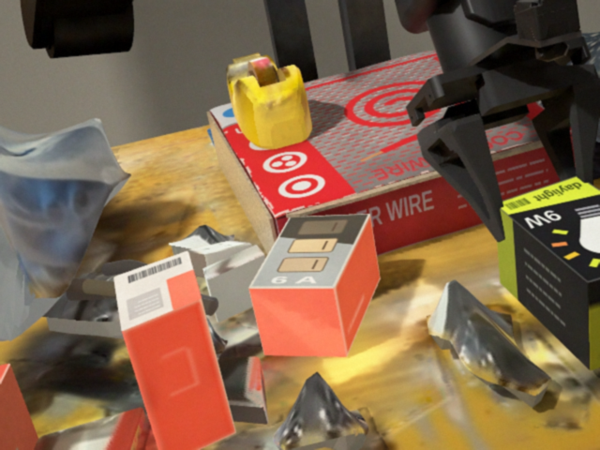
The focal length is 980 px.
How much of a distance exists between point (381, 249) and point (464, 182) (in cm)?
9.8

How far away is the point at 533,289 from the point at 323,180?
6.96 inches

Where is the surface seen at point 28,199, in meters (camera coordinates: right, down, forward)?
(-0.182, -0.017, 0.660)

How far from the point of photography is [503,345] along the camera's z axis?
1.761 ft

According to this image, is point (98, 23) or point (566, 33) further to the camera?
point (98, 23)

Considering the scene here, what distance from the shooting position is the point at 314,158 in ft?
2.328

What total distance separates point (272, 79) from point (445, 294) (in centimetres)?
24.9

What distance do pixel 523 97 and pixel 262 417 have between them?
9.37 inches

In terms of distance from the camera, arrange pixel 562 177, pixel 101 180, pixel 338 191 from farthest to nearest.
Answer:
pixel 101 180 → pixel 338 191 → pixel 562 177

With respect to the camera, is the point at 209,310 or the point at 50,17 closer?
the point at 209,310

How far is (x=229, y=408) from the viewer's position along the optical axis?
1.756ft

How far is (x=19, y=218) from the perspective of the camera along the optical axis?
25.13 inches

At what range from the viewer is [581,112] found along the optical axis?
22.85 inches

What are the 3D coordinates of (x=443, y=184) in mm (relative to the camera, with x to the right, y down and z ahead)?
(99, -28, 674)

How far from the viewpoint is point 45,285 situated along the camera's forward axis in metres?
0.618

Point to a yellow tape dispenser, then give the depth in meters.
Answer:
(262, 94), 0.722 meters

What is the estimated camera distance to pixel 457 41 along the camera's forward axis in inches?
23.24

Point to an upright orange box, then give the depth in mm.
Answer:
[199,403], 525 mm

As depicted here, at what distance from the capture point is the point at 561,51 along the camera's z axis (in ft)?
1.701
